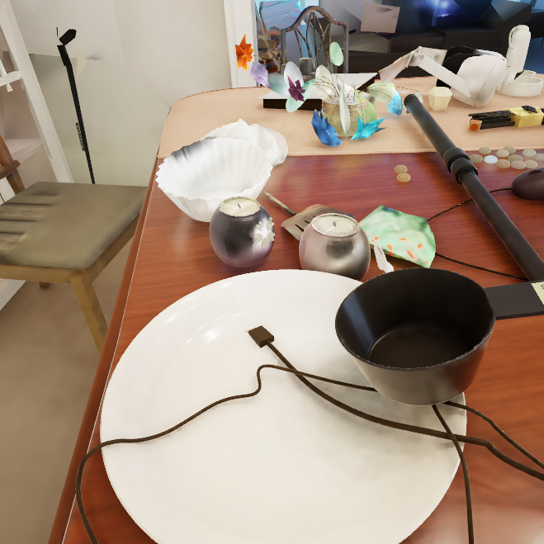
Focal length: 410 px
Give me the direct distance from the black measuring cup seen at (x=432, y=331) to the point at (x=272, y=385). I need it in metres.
About 0.116 metres.
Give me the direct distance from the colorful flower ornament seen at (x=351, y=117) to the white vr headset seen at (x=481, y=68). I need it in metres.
About 0.322 metres.
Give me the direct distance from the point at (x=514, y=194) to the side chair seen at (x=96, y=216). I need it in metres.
About 1.133 metres.
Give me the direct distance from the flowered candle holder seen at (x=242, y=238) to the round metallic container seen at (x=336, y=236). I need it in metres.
About 0.091 metres.
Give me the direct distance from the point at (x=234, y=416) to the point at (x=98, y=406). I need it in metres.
About 0.101 metres.
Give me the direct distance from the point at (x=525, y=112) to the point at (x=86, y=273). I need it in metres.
About 1.062 metres.
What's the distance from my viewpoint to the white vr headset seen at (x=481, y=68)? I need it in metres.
The depth is 0.792 metres.
